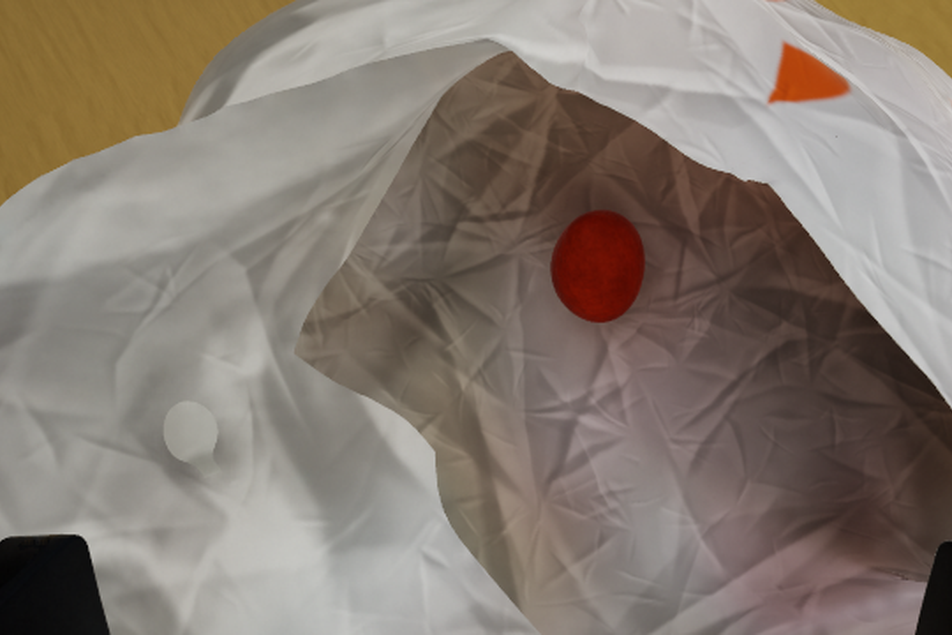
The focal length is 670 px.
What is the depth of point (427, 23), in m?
0.147
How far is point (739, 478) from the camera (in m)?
0.291
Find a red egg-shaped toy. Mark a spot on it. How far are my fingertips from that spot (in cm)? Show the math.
Where the fingertips would meet: pixel (513, 534), depth ≈ 8.3 cm
Red egg-shaped toy: pixel (591, 279), depth ≈ 27.8 cm
Forward = object depth - fingertip depth = 27.8 - 8.3 = 19.5 cm
Right of the fingertips ≈ 2.7 cm
Down from the fingertips ≈ -4.3 cm
Straight-line distance = √(forward² + right² + down²) = √(19.5² + 2.7² + (-4.3)²) = 20.2 cm
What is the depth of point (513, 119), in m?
0.335
